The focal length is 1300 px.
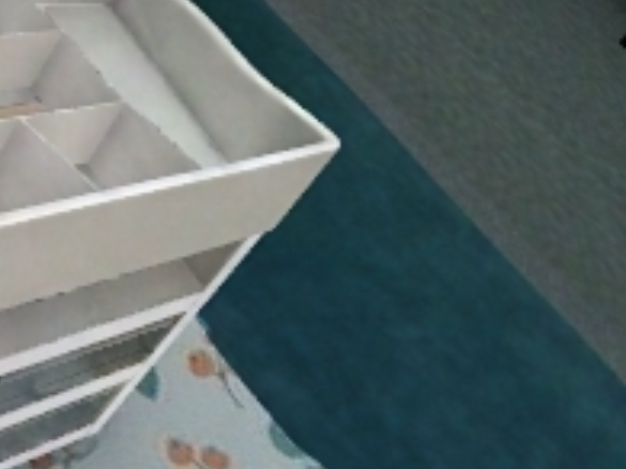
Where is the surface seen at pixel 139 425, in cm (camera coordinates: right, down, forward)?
(-10.2, 11.2, 76.2)

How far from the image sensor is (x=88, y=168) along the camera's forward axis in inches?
22.62

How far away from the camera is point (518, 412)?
0.987 metres

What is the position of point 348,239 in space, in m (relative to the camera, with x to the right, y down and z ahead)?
(0.027, 0.003, 1.009)

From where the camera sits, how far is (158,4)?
2.117ft

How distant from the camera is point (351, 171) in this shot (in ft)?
3.527

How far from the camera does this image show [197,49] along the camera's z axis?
636mm

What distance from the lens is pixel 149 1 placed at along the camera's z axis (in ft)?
2.128

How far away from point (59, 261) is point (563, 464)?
58.1 centimetres

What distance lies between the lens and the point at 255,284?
0.909 metres

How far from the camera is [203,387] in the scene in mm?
813

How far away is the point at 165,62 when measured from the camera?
650mm

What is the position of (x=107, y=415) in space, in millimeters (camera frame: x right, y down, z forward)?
(-115, 101, 727)
